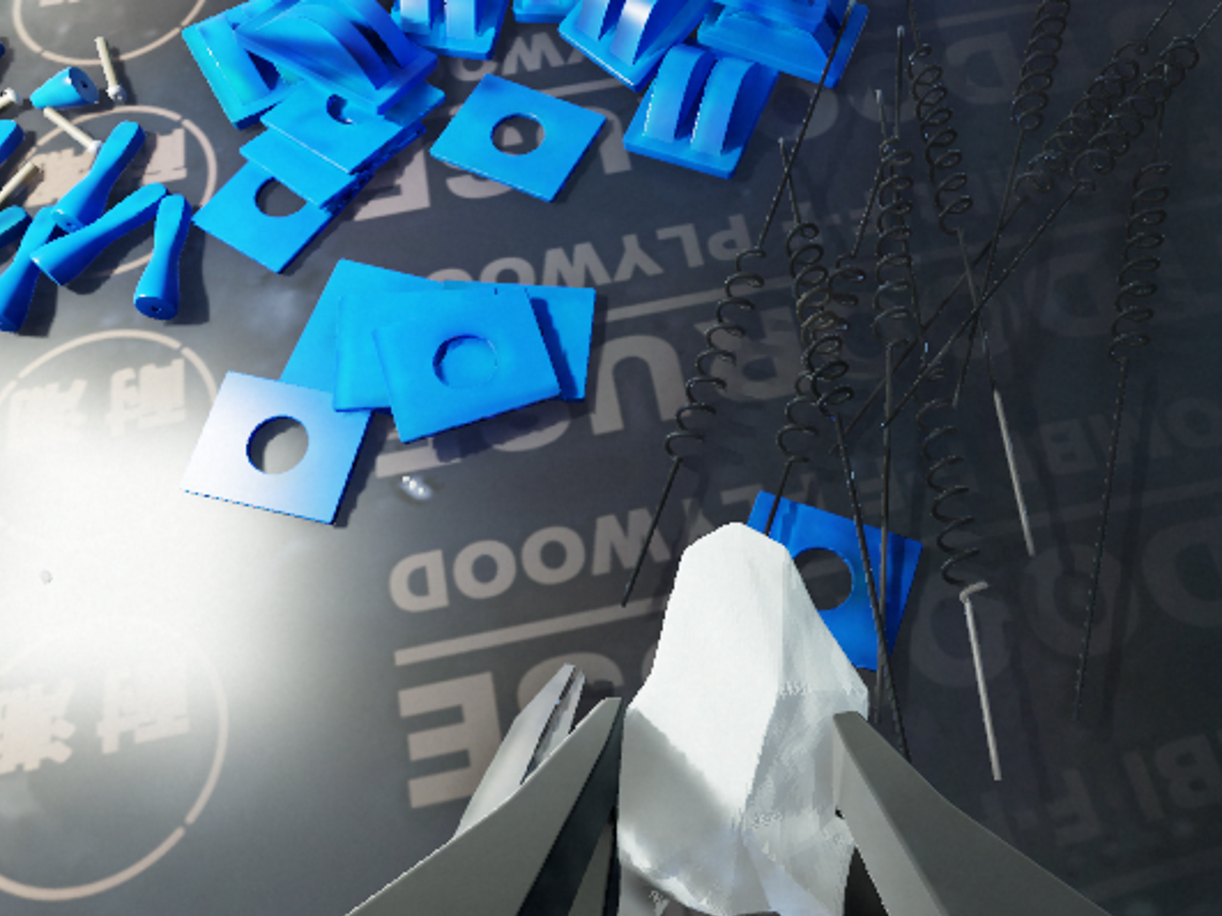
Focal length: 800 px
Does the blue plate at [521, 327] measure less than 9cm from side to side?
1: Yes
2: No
1

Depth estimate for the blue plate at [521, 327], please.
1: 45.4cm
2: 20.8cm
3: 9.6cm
2

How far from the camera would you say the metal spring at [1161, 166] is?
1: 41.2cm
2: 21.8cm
2

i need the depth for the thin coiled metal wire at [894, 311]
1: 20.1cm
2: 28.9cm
1

